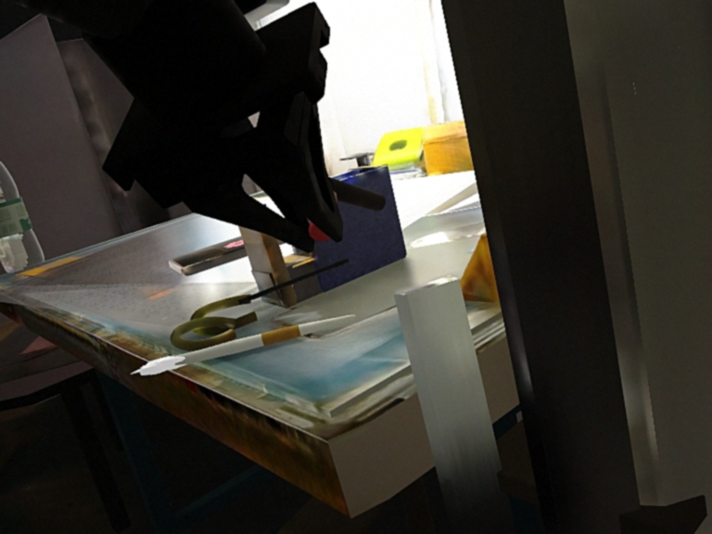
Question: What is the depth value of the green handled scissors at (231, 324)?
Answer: approximately 47 cm

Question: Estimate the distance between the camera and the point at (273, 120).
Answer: approximately 27 cm

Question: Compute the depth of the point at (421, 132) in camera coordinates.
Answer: approximately 102 cm

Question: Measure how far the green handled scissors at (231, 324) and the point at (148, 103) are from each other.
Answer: approximately 23 cm

